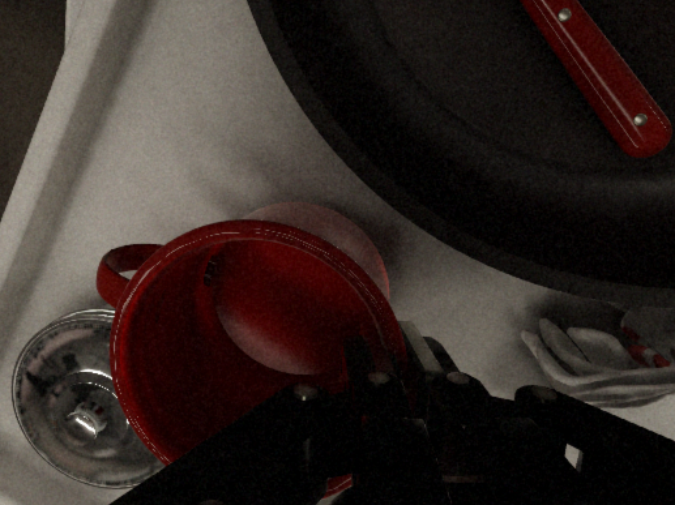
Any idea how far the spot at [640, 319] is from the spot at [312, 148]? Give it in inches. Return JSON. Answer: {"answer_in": 6.3}
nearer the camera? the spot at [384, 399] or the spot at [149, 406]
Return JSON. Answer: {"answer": "spot at [384, 399]"}
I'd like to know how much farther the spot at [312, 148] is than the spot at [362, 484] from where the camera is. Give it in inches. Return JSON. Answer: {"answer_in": 5.6}
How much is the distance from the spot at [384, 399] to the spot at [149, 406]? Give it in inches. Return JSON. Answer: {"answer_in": 3.4}
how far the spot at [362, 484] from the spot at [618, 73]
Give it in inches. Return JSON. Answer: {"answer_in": 7.3}
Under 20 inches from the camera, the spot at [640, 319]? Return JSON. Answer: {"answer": true}
